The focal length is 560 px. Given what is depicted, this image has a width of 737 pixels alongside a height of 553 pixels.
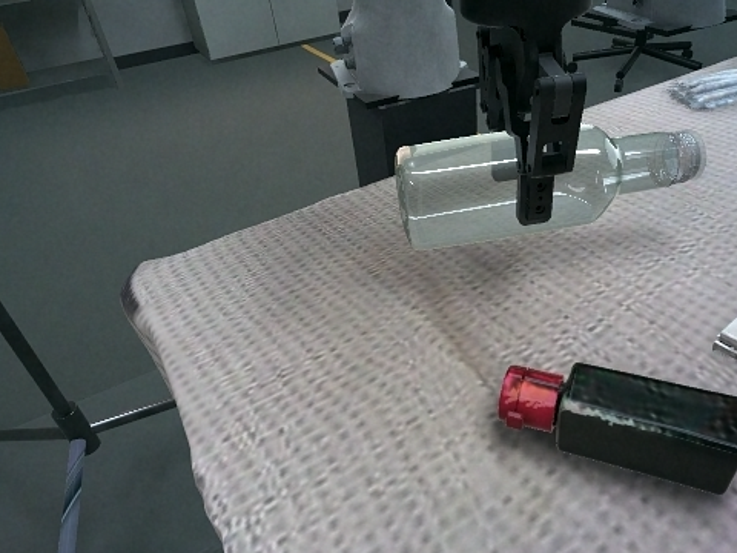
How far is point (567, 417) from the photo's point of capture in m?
0.251

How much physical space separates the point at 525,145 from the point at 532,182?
2.3 cm

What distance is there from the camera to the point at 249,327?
0.383 meters

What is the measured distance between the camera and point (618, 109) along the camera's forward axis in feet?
2.006

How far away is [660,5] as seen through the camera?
0.836 m

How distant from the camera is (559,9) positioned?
0.929 feet

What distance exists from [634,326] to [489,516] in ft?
0.522

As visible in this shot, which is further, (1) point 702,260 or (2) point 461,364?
(1) point 702,260

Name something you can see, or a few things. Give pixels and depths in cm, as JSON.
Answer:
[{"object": "clear bottle", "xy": [432, 178], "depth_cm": 34.6}, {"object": "black bottle", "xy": [634, 404], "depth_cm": 24.5}]

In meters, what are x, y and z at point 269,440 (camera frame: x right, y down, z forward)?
(-0.053, 0.088, 0.304)

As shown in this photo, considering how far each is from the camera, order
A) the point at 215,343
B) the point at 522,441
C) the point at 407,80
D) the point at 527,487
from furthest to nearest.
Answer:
the point at 407,80 → the point at 215,343 → the point at 522,441 → the point at 527,487

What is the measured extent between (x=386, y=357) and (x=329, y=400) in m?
0.045

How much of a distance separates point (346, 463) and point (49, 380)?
82.9cm

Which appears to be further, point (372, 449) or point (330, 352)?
point (330, 352)

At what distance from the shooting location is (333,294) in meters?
0.401

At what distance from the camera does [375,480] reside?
0.900 feet

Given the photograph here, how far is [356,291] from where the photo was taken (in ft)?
1.315

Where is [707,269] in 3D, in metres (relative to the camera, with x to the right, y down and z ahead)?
(0.234, -0.005, 0.367)
